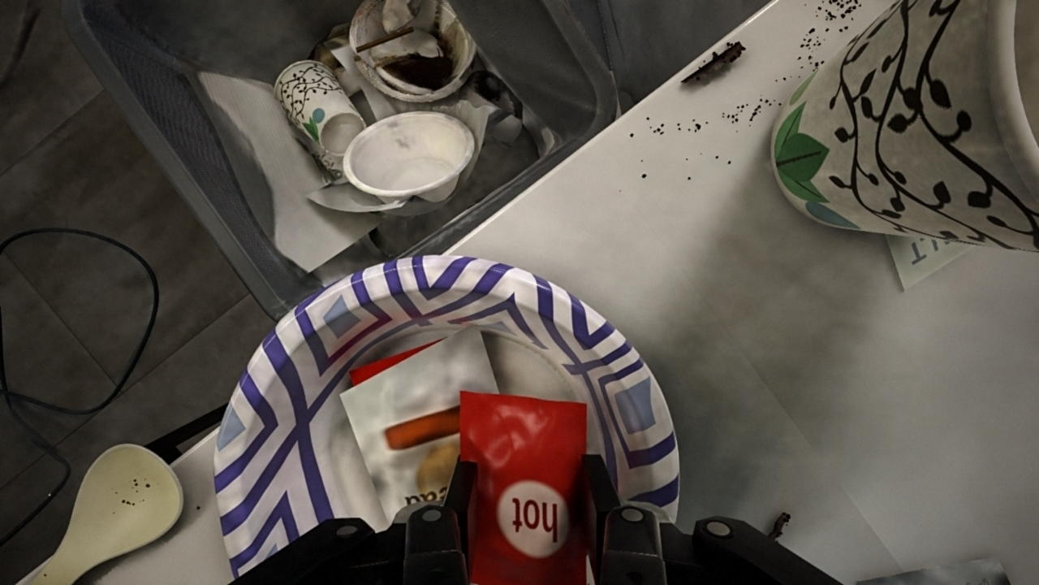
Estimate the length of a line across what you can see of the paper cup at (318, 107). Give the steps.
True span ~ 7.4 cm
Edges: (299, 127), (340, 86)
Apparent span = sqrt((340 - 299)**2 + (127 - 86)**2) = 58 px
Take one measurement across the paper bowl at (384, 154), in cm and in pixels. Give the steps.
True span ~ 15.3 cm
Edges: (343, 159), (472, 155)
Apparent span = sqrt((472 - 343)**2 + (159 - 155)**2) = 129 px
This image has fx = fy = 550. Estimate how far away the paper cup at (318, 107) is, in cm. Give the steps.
Distance from the camera = focal length * true span / apparent span = 550 * 7.4 / 58 = 70.2 cm
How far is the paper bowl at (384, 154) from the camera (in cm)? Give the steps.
Distance from the camera = focal length * true span / apparent span = 550 * 15.3 / 129 = 65.2 cm
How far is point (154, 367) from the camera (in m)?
1.091
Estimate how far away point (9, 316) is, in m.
1.085
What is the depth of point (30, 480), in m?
1.112
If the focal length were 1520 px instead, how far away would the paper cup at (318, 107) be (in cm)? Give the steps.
Distance from the camera = focal length * true span / apparent span = 1520 * 7.4 / 58 = 193.9 cm
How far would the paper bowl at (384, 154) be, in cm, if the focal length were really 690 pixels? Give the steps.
Distance from the camera = focal length * true span / apparent span = 690 * 15.3 / 129 = 81.8 cm
